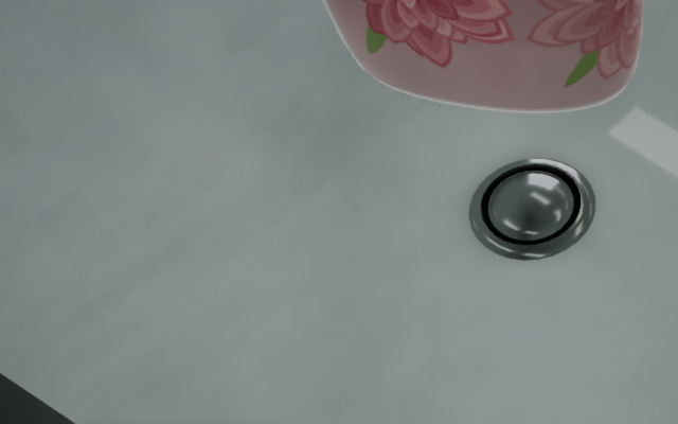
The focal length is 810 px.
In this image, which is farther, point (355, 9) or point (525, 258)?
point (525, 258)

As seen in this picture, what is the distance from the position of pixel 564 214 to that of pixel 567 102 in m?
0.223

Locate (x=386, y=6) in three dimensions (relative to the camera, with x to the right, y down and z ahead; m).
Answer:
(0.011, -0.049, 0.195)

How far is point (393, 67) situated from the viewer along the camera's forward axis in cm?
21.5

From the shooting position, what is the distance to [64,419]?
0.181 metres

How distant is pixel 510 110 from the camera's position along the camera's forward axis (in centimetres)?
21.1

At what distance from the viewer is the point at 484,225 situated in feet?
1.400

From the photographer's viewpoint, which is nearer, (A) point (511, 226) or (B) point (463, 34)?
(B) point (463, 34)

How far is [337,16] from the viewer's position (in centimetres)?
21.5

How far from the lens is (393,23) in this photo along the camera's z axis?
199mm

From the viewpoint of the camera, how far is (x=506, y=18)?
18.1 centimetres

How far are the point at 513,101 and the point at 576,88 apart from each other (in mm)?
16

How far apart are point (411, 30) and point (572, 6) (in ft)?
0.130

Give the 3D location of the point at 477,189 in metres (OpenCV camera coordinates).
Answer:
(0.076, -0.013, 0.445)

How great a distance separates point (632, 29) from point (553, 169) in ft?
0.835

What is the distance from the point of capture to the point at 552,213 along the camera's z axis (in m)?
0.414
